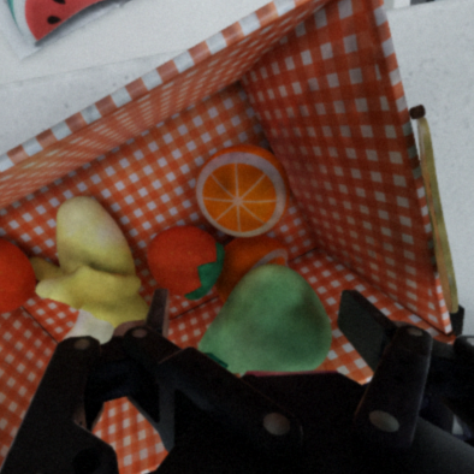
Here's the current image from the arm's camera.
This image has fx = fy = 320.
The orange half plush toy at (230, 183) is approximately 5.4 cm in width.
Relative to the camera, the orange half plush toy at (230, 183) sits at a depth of 17.8 cm.
